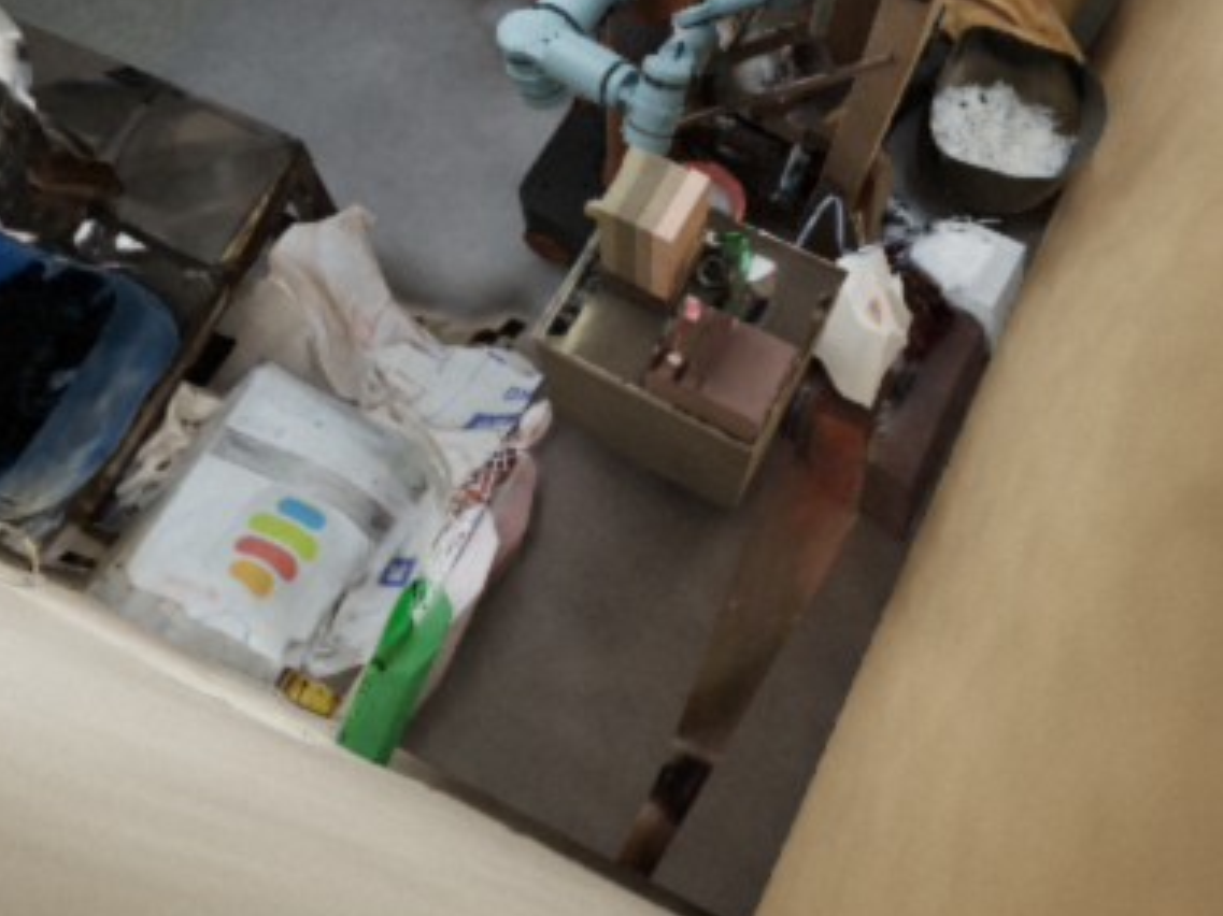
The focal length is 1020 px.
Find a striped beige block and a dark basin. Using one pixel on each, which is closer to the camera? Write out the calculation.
Striped beige block: at (646, 275), depth ≈ 158.5 cm
Dark basin: at (1037, 69), depth ≈ 226.8 cm
Comparison: 158.5 < 226.8
Answer: striped beige block
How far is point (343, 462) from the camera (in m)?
2.169
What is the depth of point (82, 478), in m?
1.853
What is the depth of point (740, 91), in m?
2.198
